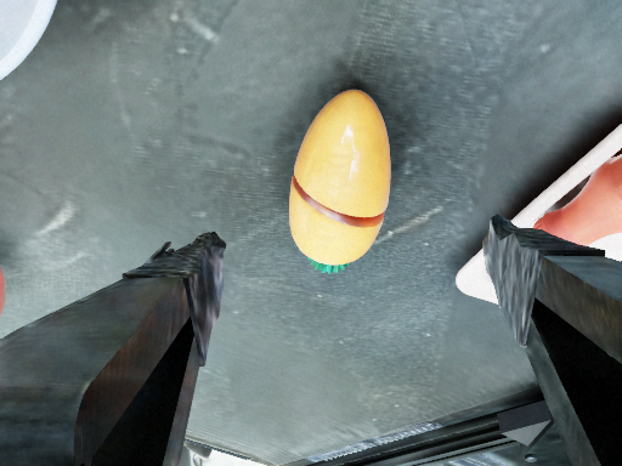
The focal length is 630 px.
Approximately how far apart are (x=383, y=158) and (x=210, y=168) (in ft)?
0.24

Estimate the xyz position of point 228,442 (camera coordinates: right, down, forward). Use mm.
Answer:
(-64, 163, 495)

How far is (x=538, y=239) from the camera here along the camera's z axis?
0.13 meters

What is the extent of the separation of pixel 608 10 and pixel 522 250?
0.10 m

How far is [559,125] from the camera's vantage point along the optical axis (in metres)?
0.22

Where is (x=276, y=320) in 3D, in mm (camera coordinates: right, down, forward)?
(-18, 47, 337)

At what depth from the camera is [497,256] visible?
0.468ft

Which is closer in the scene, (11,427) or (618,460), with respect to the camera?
(11,427)

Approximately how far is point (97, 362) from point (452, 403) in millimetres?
383

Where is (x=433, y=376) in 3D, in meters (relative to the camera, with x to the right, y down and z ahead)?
(0.076, 0.090, 0.396)

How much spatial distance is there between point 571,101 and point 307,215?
0.318 feet

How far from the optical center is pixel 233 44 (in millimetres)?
195

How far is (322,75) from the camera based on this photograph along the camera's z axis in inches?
8.05

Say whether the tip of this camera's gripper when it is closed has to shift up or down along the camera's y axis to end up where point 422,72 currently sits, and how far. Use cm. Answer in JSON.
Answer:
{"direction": "up", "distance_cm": 5.3}

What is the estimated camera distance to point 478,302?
1.058 ft

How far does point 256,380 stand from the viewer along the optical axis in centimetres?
40.0

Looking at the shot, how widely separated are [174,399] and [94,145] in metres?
0.14

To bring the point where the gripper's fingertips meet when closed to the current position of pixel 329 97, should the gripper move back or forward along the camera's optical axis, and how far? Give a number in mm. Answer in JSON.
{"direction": "forward", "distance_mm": 60}

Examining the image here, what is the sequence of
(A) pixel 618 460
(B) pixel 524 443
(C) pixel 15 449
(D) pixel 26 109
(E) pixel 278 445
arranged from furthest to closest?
(E) pixel 278 445, (B) pixel 524 443, (D) pixel 26 109, (A) pixel 618 460, (C) pixel 15 449

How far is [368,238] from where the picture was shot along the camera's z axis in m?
0.22

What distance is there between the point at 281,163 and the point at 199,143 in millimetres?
31

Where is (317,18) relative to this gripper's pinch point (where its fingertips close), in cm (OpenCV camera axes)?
(-0.9, -6.5, 3.6)

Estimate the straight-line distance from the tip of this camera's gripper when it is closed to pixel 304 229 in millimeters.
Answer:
72

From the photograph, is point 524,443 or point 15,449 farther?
point 524,443

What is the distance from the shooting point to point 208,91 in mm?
210

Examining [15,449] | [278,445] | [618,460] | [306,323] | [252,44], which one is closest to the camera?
[15,449]

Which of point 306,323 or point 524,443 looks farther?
point 524,443
